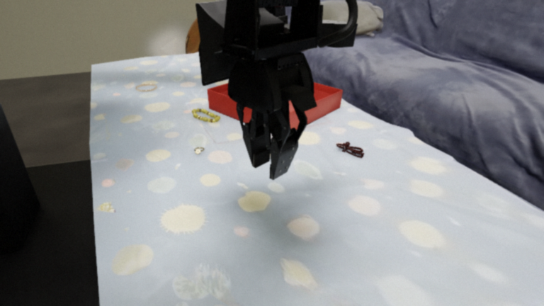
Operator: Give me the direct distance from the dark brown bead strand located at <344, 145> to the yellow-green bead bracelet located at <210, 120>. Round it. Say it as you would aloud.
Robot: Twelve inches.
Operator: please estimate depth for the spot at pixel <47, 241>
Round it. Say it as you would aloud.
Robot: Twenty-seven inches.
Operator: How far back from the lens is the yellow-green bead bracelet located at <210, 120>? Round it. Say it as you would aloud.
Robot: Thirty inches.
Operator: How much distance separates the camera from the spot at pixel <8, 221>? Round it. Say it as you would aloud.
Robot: Twenty-five inches.
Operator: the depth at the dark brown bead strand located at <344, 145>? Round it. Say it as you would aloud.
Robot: Twenty-six inches.
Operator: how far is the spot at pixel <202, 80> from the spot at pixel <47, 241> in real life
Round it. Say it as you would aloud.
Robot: Twenty-two inches.
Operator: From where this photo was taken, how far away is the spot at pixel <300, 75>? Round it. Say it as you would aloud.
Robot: Fifteen inches.
